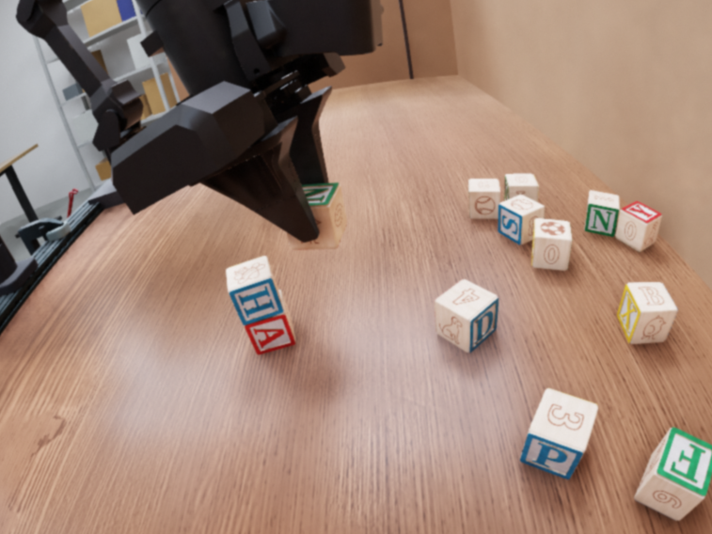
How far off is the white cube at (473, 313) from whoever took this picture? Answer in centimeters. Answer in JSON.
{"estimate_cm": 24.2}
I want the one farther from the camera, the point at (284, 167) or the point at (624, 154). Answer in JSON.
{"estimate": "point at (624, 154)"}
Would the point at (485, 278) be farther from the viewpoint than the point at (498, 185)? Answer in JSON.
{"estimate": false}
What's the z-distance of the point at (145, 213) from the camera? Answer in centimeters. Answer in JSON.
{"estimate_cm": 56.3}
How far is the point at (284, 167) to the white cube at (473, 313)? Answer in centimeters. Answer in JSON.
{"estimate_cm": 13.6}
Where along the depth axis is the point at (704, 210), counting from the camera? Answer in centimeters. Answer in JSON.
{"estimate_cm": 25.4}
